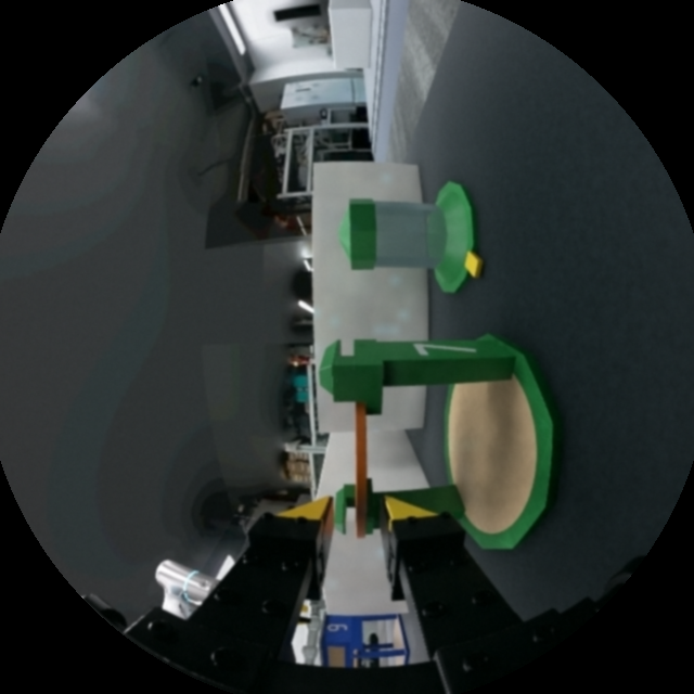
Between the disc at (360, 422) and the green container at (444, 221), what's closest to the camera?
Closer: the disc
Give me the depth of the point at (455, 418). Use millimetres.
Roughly 197mm from the viewpoint.
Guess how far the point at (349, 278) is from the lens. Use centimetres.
It's 29.9cm away.
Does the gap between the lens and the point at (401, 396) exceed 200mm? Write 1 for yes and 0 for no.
1
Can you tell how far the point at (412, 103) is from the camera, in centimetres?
Roughly 24.4cm.
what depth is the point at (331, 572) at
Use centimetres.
24.3cm, roughly.
